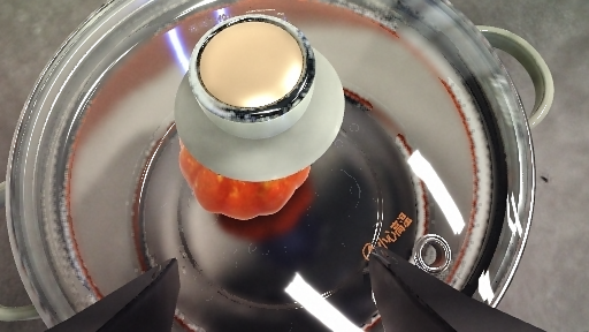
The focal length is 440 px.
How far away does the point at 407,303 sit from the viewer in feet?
0.312

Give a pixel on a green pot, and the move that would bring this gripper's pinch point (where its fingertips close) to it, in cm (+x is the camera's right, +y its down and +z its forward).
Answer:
(515,44), offset (12.6, -9.7, 11.1)

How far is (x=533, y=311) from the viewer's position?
0.976ft

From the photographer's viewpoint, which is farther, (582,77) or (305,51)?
(582,77)

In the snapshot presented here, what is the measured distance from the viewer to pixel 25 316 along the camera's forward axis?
0.192 meters

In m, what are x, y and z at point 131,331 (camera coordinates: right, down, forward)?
(-0.035, 0.035, 0.095)

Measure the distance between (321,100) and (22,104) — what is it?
318 millimetres

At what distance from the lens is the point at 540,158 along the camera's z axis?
341 mm

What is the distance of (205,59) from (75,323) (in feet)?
0.321

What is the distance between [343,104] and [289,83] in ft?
0.114

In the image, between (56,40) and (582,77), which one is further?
(56,40)

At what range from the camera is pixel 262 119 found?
14.8 cm

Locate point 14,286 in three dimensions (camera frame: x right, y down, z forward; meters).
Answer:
(-0.202, 0.086, 0.316)

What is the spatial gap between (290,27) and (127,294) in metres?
0.106

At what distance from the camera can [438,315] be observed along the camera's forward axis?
0.083m

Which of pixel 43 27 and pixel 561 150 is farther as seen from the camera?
pixel 43 27

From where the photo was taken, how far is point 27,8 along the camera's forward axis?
0.420 meters

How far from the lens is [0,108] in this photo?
37.6 centimetres
